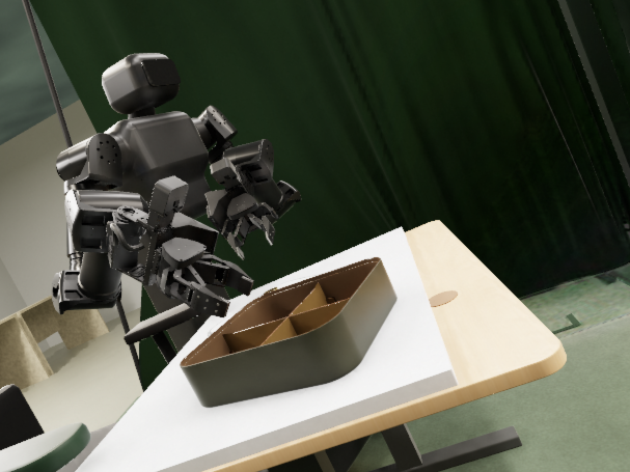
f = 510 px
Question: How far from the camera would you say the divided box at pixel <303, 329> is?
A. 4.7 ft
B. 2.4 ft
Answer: B.

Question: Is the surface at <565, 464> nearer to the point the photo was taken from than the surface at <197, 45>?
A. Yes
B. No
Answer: A.

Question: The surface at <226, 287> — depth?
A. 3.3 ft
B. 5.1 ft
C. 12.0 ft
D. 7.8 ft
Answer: D.

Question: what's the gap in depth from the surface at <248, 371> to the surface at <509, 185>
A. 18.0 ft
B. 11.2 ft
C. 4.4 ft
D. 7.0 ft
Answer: C.

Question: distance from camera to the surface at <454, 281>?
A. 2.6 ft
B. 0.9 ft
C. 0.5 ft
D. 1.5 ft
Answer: A.

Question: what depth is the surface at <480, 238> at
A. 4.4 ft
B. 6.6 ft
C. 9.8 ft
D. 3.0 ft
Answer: B.

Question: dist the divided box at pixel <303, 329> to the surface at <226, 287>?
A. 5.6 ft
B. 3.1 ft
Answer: A.

